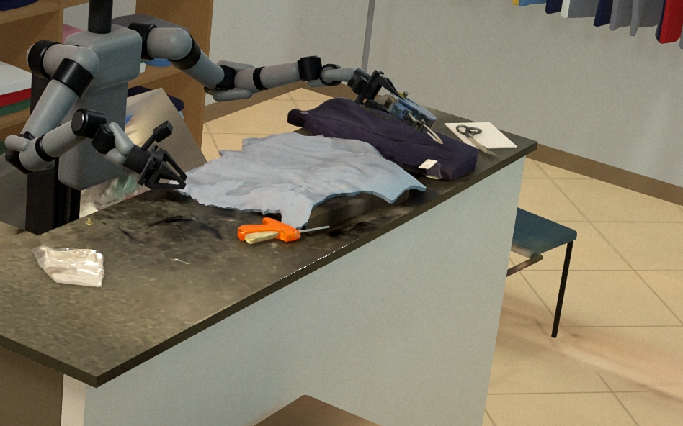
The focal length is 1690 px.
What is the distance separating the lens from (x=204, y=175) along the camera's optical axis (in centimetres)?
422.1

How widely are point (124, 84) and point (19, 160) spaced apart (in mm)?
479

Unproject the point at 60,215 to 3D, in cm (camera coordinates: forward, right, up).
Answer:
(450.0, -74.8, -0.7)

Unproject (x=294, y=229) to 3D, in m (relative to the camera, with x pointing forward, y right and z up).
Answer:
(3.947, -0.110, -0.040)

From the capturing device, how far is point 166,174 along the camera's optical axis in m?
3.83

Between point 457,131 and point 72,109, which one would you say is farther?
point 457,131

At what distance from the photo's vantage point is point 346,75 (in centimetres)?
442.1

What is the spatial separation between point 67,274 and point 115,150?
321 mm

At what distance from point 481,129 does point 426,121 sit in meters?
0.45

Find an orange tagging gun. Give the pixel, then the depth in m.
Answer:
(281, 231), 3.931 m

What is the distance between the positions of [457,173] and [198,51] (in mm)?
752

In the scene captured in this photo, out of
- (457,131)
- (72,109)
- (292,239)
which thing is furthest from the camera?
(457,131)

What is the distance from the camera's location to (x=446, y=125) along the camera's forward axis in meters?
4.82

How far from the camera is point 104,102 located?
4.33 meters

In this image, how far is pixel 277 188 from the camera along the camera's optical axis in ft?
13.55

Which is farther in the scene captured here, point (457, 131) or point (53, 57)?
point (457, 131)

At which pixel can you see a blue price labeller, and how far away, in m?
[403,108], 4.344 m

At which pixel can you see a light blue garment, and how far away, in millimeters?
(305, 178), 4222 millimeters

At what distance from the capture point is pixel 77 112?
12.456 ft

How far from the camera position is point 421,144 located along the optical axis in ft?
14.87
